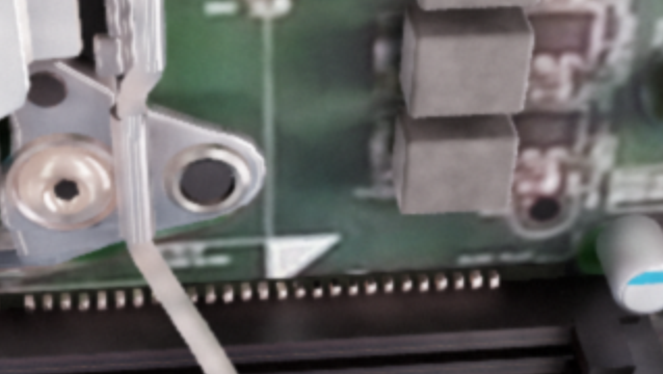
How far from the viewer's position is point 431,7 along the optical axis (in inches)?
4.88

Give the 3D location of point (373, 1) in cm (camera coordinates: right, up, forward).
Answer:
(0.3, 1.5, 13.0)

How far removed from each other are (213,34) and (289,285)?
3.0cm

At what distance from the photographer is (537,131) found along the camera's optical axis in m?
0.141

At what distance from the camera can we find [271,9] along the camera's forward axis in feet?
0.423

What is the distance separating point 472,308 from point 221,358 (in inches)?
1.30

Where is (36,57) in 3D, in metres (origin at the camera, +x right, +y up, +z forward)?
(-0.022, 0.010, 0.117)

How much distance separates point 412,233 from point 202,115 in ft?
0.081

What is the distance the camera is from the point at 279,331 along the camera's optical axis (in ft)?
0.477

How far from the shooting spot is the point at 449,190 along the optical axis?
0.448 ft

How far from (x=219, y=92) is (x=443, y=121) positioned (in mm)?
20

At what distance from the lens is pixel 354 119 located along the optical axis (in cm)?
13.7

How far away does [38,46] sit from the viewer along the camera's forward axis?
0.116 meters

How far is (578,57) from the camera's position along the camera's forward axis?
0.447ft

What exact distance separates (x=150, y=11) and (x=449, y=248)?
0.048 metres

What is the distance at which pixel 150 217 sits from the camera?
132 mm

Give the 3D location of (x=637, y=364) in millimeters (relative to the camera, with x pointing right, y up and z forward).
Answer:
(28, -16, 145)
